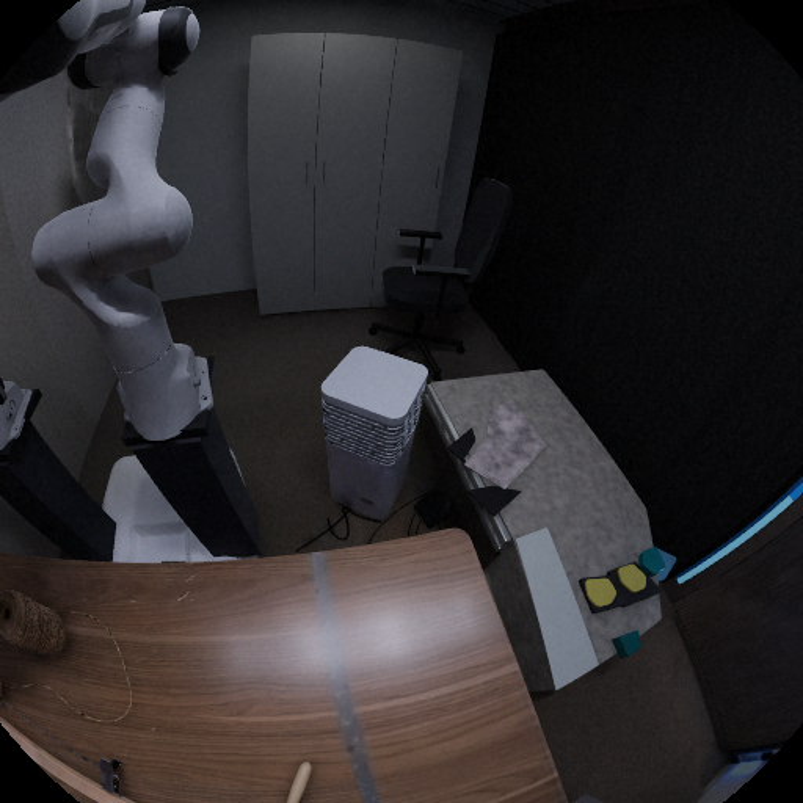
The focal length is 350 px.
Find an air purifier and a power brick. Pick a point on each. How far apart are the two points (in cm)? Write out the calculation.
Air purifier: at (366, 441), depth ≈ 106.3 cm
Power brick: at (428, 504), depth ≈ 142.3 cm
Gap across the image ≈ 37.6 cm
Depth gap = 142.3 - 106.3 = 36.0 cm
Distance = √(gap across the image² + depth gap²) = √(37.6² + 36.0²) = 52.1 cm
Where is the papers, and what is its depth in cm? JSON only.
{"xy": [496, 465], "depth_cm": 127.8}
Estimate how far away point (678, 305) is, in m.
1.03
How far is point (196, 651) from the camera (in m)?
0.30
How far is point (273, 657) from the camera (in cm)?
32.3
